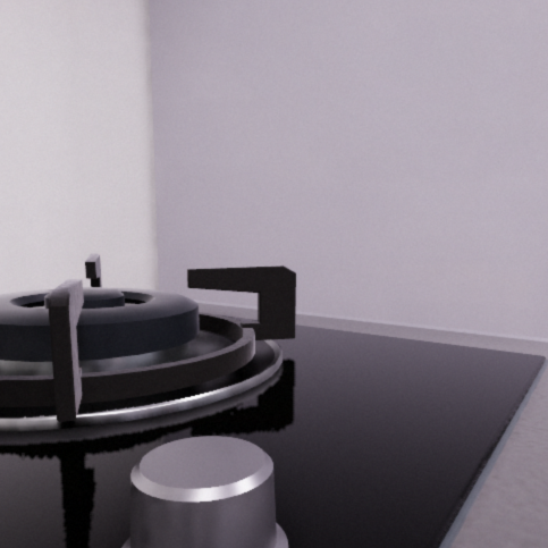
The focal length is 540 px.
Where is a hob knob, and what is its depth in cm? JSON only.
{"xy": [226, 547], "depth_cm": 11.7}
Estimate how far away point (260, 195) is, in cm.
61.5
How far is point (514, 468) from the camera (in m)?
0.208
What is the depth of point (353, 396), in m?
0.269
